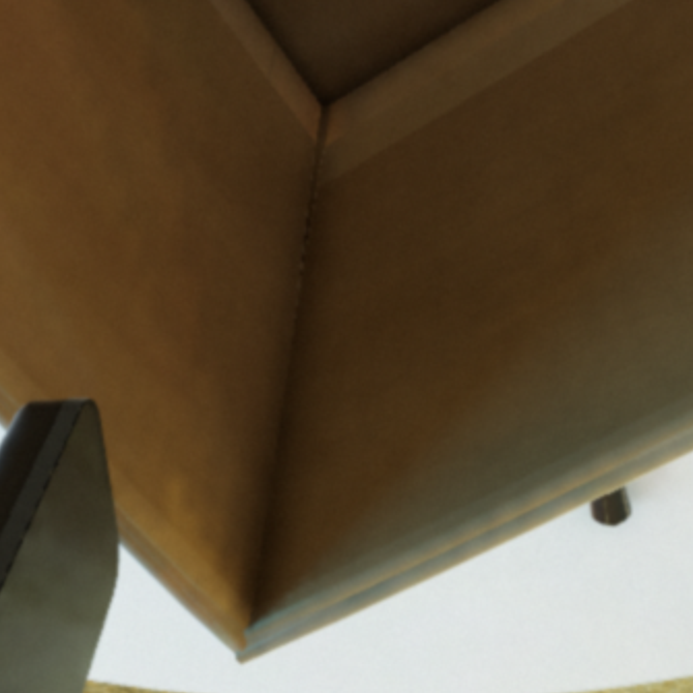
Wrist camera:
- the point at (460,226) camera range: 0.233m
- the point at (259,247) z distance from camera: 0.250m
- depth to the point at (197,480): 0.187m
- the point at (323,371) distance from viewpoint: 0.225m
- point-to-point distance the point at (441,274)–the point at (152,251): 0.063m
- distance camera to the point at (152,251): 0.207m
